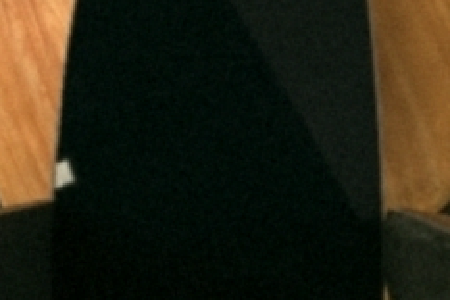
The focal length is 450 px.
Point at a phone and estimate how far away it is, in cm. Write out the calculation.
Position in the image: (166, 139)
Edges: (56, 123), (380, 123)
Size in the image = 380 - 56 = 324 px
Actual size: about 7.0 cm
Depth = focal length * actual size / size in the image = 450 * 7.0 / 324 = 9.7 cm
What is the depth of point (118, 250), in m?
0.085
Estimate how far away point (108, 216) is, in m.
0.086
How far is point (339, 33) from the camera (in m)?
0.098
